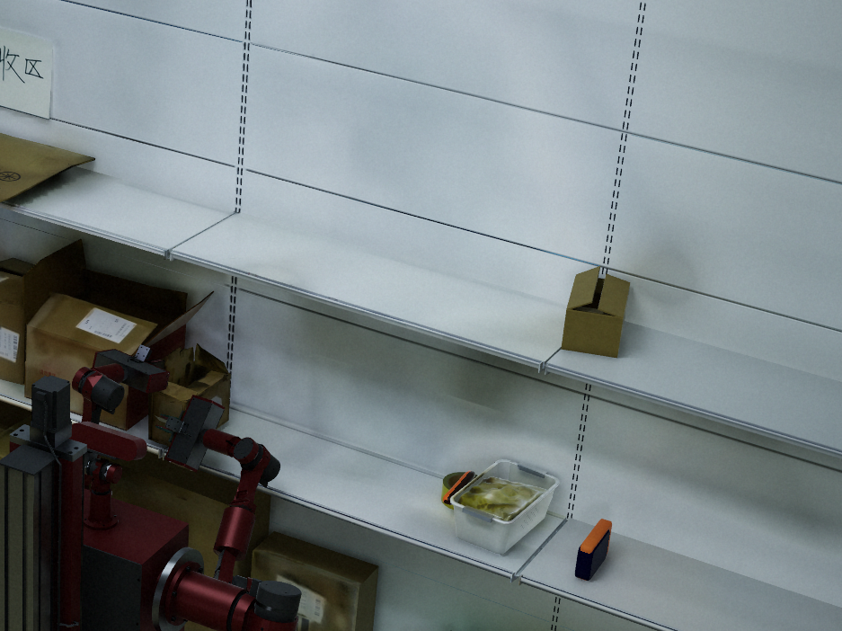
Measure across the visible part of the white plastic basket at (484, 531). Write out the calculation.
True size ≈ 16.6 cm
Edges: (478, 475), (527, 533)
Size in the image = √((527 - 478)² + (533 - 475)²) = 76 px
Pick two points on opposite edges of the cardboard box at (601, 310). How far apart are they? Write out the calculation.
True size ≈ 11.8 cm
Edges: (567, 305), (625, 314)
Size in the image = √((625 - 567)² + (314 - 305)²) = 59 px
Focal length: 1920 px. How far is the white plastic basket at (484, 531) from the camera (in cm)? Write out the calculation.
Depth = focal length × true size / size in the image = 1920 × 16.6 / 76 = 419.4 cm
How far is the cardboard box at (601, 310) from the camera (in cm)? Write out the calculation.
Depth = focal length × true size / size in the image = 1920 × 11.8 / 59 = 384.0 cm
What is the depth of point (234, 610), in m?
3.684
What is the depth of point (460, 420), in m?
4.360
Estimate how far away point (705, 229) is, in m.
3.901
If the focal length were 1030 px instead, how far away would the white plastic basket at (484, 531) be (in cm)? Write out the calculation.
Depth = focal length × true size / size in the image = 1030 × 16.6 / 76 = 225.0 cm
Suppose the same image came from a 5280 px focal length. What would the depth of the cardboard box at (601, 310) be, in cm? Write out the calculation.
Depth = focal length × true size / size in the image = 5280 × 11.8 / 59 = 1056.0 cm
